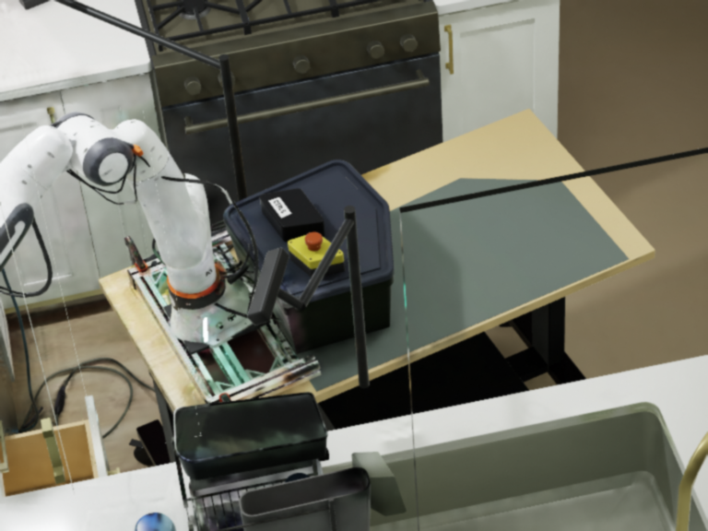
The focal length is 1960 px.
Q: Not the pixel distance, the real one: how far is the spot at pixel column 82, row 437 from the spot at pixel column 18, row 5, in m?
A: 1.31 m.
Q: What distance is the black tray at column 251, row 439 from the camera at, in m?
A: 3.84 m.
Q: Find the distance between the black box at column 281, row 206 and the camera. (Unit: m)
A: 4.58 m.
